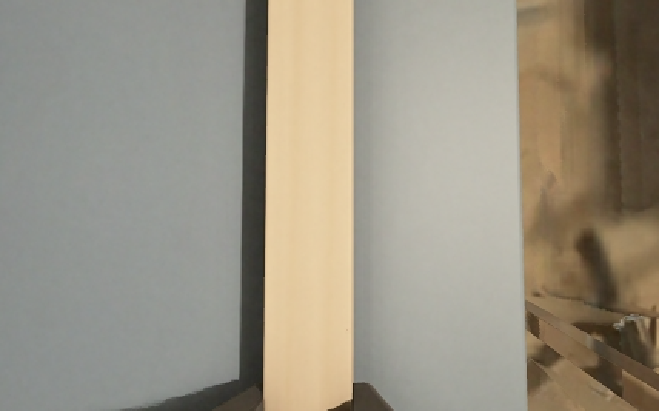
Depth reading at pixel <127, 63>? 10.6 cm
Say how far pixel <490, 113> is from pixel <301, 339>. 6.2 cm
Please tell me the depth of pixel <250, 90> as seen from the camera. 10.5 cm
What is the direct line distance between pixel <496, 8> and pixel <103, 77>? 8.3 cm
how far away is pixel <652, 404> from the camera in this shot 48.0 cm
